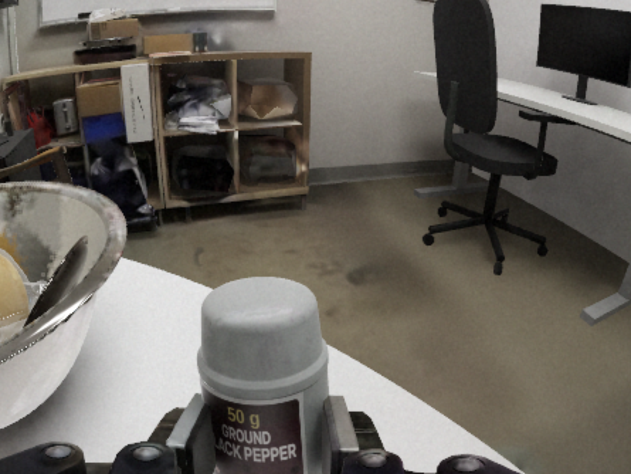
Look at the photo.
I'd like the distance from the camera to the pepper shaker at pixel <250, 322>. Use millimetres. Digits only.

96

I'd like the distance from the camera to the spot at <257, 278>. Use millimetres. Digits only.

117

I'd like the distance from the camera to the spot at <498, 332>. Use millimetres. Digits only.

1352

